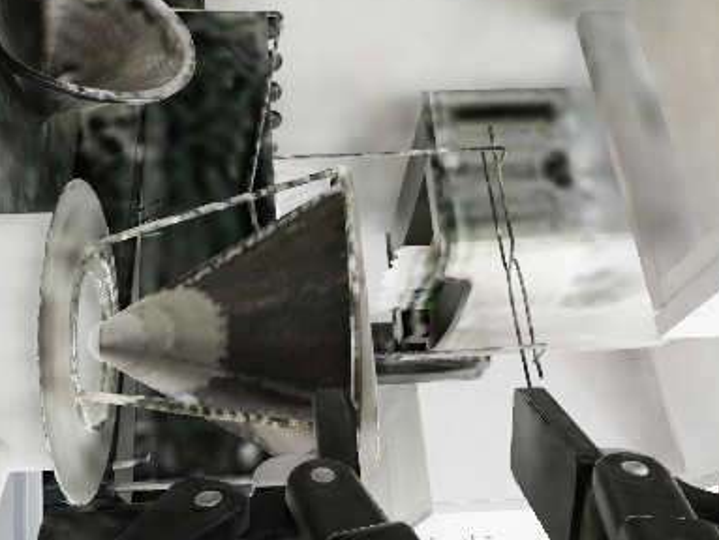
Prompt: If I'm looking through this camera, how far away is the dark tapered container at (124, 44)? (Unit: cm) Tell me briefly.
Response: The dark tapered container at (124, 44) sits about 47.3 centimeters away.

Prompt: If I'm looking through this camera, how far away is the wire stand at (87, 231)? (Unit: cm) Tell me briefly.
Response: The wire stand at (87, 231) sits about 22.9 centimeters away.

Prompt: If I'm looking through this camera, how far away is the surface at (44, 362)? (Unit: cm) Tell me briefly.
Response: The surface at (44, 362) sits about 18.2 centimeters away.

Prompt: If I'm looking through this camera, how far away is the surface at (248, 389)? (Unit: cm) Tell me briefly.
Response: The surface at (248, 389) sits about 20.6 centimeters away.

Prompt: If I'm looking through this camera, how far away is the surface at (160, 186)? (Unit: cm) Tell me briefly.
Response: The surface at (160, 186) sits about 54.0 centimeters away.

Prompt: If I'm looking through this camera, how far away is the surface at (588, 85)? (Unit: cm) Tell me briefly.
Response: The surface at (588, 85) sits about 83.6 centimeters away.

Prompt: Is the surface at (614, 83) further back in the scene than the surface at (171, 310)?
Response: yes

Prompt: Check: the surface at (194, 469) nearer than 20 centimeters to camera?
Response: no

